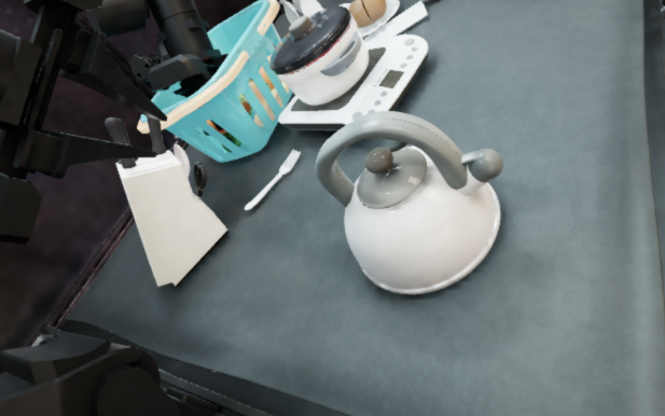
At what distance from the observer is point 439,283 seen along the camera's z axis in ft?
0.975

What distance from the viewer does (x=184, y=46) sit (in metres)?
0.548

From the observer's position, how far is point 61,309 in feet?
2.063

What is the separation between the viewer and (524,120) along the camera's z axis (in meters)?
0.360

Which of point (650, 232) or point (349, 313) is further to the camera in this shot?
point (349, 313)

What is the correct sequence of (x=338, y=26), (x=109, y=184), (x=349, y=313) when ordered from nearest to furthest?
(x=349, y=313) → (x=338, y=26) → (x=109, y=184)

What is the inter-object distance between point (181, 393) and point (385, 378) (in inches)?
6.15

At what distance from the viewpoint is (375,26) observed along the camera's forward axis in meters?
0.649

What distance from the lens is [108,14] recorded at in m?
0.496

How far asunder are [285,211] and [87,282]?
39.7 centimetres

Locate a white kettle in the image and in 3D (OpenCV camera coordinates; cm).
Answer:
(411, 243), at (5.4, 2.4, 28.1)

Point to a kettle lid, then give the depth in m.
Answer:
[393,178], 0.286 m

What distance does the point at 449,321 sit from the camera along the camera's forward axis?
11.21 inches

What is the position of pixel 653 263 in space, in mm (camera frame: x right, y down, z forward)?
(187, 32, 237)

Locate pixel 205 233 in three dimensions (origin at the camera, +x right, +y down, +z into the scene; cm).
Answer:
(-15.5, 3.1, 50.1)

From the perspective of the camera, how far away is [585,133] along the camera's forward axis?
1.039ft

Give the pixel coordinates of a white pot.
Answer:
(335, 63)

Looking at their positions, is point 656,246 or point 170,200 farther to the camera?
point 170,200

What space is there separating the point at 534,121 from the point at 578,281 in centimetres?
15.8

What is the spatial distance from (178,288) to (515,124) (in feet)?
1.379
